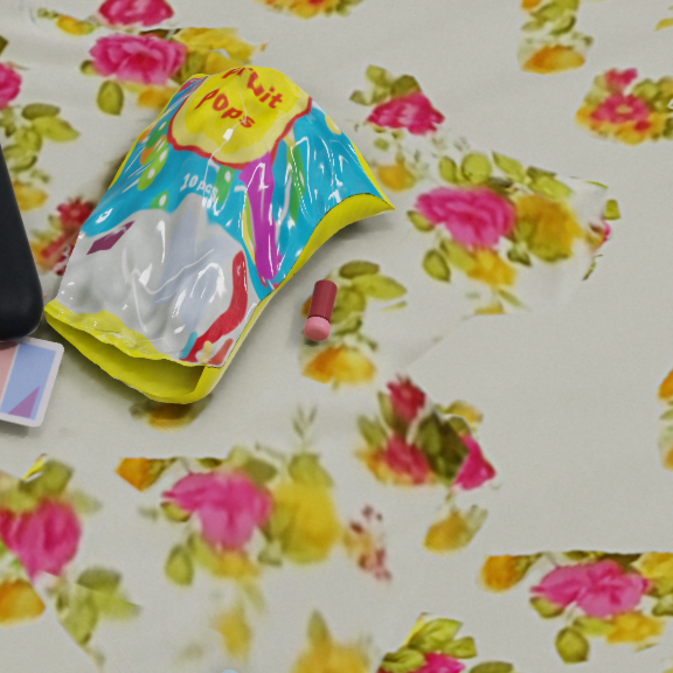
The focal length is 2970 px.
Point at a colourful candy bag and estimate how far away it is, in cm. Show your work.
Position in the image: (164, 269)
Edge pixels: (80, 351), (325, 112)
Size in pixels = sqrt((325 - 80)^2 + (351 - 112)^2) = 342 px
Physical size: about 20.2 cm
Distance from the camera = focal length * physical size / size in pixels = 2970 * 20.2 / 342 = 175.4 cm
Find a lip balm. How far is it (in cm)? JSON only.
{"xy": [319, 314], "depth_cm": 163.3}
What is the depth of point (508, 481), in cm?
159.2
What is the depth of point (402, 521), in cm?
157.7
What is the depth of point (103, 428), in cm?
160.2
